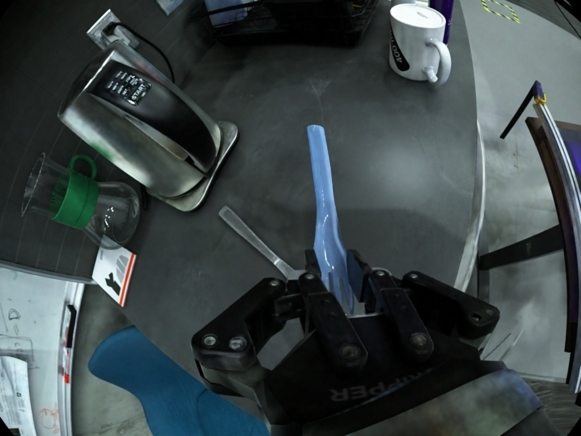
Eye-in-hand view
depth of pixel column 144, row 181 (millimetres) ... 302
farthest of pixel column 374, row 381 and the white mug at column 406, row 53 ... white mug at column 406, row 53
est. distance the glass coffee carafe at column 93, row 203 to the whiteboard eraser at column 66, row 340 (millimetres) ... 487
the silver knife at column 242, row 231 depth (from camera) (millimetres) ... 317
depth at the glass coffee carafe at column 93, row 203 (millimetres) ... 298
